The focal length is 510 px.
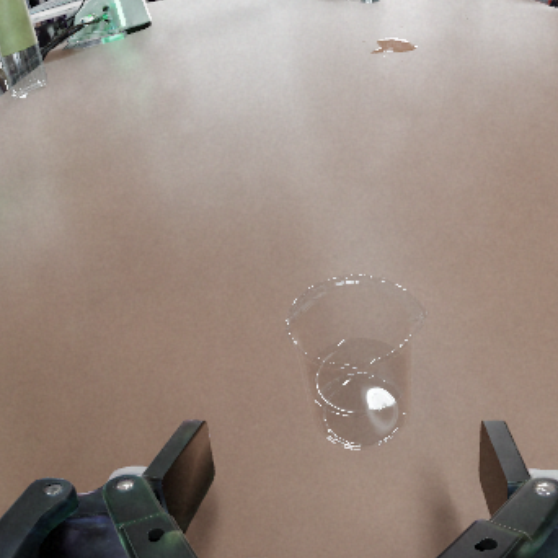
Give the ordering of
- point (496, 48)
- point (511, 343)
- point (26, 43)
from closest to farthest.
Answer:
point (511, 343)
point (496, 48)
point (26, 43)

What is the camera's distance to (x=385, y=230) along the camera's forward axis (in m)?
0.321

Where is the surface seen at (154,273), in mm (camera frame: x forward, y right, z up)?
(326, -82, 4)

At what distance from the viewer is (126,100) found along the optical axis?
2.135 feet

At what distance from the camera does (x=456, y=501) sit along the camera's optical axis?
0.175 m

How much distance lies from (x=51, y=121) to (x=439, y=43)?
57.7 centimetres

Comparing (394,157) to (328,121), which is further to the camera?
(328,121)

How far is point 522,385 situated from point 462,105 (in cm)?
35.7

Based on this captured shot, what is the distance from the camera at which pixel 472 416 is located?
204 millimetres

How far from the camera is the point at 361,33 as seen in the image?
0.774 meters

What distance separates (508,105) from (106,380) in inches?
17.71

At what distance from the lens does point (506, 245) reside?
0.950 ft

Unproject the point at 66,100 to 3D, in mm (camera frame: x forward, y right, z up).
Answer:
(726, -345, 272)

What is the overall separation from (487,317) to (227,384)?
0.448 feet

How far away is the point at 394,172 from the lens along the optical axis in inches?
14.95

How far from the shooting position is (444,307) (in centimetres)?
25.8

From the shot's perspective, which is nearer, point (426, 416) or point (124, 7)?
point (426, 416)
